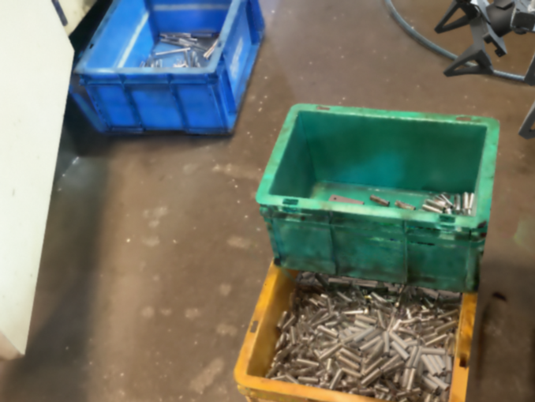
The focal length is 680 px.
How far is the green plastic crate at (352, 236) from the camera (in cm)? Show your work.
Real size ~ 30.9 cm
Opposite edges: (261, 180), (490, 206)
Size in the image = sqrt((490 - 261)**2 + (206 - 180)**2) = 230 px
Depth = focal length * real size / size in the image = 680 * 30.9 / 230 = 91.4 cm
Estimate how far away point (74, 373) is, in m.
1.17
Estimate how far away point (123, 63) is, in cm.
160.6
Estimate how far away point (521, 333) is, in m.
1.11
